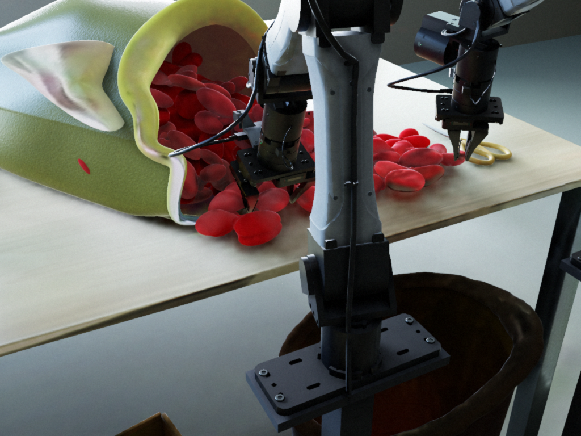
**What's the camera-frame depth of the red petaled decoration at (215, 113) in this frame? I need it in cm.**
101.3 cm

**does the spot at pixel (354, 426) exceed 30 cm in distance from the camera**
yep

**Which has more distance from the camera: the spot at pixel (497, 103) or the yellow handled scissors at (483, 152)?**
the yellow handled scissors at (483, 152)

